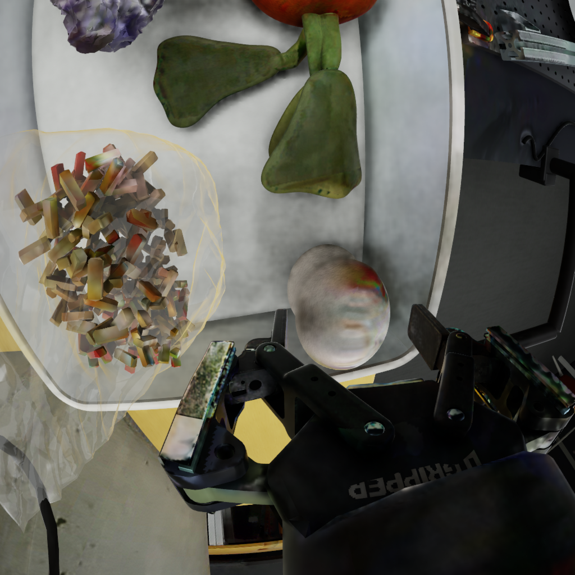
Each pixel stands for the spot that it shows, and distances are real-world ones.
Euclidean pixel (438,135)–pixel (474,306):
180 centimeters
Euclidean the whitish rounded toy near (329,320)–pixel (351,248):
10 centimeters
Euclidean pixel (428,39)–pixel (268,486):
21 centimeters
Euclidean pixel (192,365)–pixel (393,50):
27 centimeters
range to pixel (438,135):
13 centimeters
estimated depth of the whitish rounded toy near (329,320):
15 centimeters
